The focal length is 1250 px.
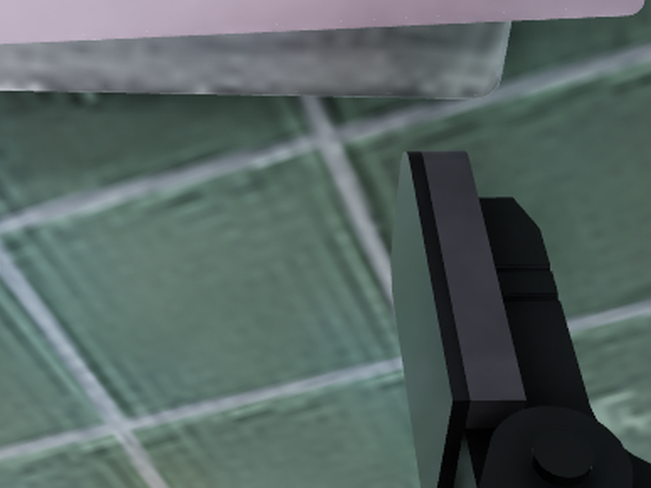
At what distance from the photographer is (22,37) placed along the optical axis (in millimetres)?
125

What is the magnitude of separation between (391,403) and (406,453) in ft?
0.044

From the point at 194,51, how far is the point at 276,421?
79 mm

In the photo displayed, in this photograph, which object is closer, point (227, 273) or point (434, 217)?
point (434, 217)

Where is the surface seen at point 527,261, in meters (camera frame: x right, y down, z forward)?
(0.021, 0.002, 0.132)

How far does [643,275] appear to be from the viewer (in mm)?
181

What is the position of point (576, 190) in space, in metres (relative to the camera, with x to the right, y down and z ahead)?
(0.033, -0.007, 0.169)

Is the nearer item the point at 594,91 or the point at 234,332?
the point at 594,91

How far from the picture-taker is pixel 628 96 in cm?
15.9

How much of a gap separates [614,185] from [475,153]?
0.066ft

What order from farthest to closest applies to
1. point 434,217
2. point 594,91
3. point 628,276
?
1. point 628,276
2. point 594,91
3. point 434,217

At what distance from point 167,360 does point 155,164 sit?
39 millimetres

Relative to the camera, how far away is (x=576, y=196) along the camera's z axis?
17.0 centimetres

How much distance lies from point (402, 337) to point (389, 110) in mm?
31

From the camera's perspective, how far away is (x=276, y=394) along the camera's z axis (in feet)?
0.642

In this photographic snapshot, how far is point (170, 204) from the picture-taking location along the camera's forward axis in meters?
0.167

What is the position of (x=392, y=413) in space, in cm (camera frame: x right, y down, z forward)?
(1.0, 2.7, 20.0)

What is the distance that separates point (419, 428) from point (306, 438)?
0.239 feet

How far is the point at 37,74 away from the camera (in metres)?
0.140

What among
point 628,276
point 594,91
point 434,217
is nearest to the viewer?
point 434,217

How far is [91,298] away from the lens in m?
0.179

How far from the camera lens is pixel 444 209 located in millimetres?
131
